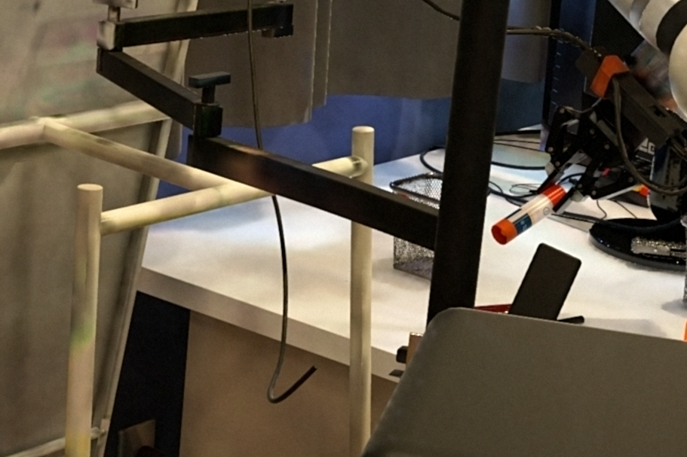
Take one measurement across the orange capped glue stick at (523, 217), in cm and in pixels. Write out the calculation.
Real size ≈ 8.1 cm
Edge pixels: (493, 238), (550, 200)
Size in pixels = √((550 − 493)² + (238 − 200)²) = 69 px
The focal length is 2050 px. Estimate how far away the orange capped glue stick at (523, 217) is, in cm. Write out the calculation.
Distance = focal length × real size ÷ size in pixels = 2050 × 8.1 ÷ 69 = 240.7 cm
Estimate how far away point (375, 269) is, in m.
2.52
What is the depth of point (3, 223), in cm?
205.2
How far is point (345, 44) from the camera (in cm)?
280.6
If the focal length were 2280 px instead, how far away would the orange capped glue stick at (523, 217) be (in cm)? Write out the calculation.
Distance = focal length × real size ÷ size in pixels = 2280 × 8.1 ÷ 69 = 267.7 cm
